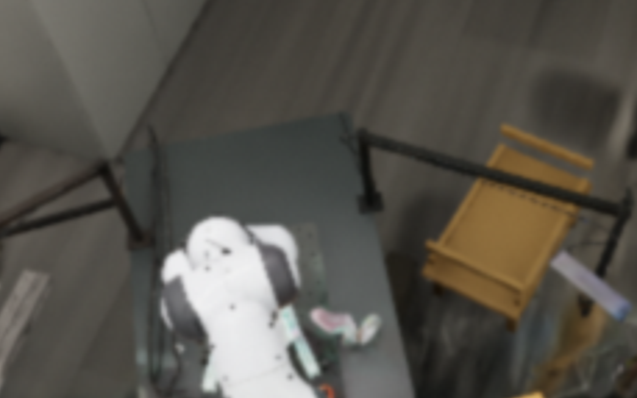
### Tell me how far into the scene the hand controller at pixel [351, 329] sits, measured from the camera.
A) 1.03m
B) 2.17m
B

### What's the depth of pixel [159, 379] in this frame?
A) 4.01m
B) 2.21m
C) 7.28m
B

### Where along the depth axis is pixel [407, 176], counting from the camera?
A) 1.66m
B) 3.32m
B

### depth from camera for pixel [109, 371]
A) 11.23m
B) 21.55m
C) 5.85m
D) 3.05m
D

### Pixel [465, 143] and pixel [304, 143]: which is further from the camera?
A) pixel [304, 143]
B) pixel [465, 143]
B

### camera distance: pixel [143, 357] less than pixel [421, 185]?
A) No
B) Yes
B

